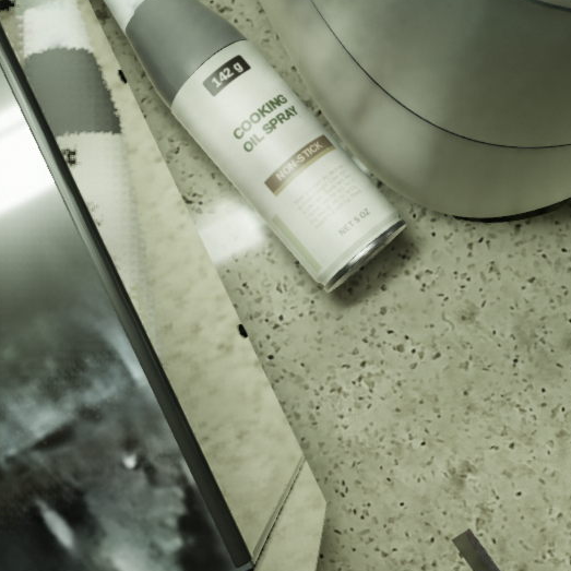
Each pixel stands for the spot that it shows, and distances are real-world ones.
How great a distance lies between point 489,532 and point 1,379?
1.089ft

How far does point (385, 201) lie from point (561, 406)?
0.14 m

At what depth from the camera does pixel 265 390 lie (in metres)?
0.45

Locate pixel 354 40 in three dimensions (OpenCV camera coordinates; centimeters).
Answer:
(2.4, -8.5, 34.3)

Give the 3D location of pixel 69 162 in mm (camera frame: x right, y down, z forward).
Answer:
(-55, -32, 250)

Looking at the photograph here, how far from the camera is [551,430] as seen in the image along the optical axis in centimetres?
50.1

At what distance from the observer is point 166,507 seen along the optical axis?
0.23 metres

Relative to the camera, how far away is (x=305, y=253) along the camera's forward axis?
1.555 feet

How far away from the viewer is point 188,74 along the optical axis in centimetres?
47.3

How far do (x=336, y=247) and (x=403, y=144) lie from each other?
72 mm

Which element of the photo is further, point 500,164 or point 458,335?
point 458,335

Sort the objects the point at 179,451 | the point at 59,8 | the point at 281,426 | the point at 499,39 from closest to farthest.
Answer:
1. the point at 179,451
2. the point at 499,39
3. the point at 59,8
4. the point at 281,426

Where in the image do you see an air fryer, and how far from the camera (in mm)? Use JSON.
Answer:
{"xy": [508, 183], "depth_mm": 420}

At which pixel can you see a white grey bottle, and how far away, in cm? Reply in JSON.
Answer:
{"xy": [176, 45], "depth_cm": 47.4}

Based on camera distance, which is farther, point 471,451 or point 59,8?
point 471,451

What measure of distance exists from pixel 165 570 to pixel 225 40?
0.31 metres

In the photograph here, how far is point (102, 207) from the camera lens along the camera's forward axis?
0.866 feet

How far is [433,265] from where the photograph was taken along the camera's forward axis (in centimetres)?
51.1

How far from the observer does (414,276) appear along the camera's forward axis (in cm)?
51.1
